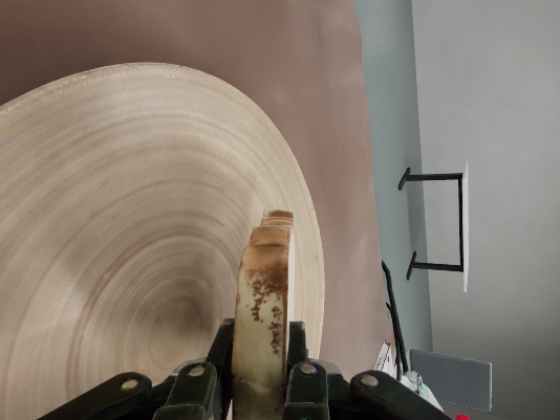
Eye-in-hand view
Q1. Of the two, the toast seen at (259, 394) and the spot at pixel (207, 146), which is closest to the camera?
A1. The toast seen at (259, 394).

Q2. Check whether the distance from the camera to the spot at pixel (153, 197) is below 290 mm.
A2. Yes.

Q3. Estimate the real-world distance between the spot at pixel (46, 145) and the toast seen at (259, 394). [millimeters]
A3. 115 mm.

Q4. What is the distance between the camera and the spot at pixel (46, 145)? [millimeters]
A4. 134 mm.

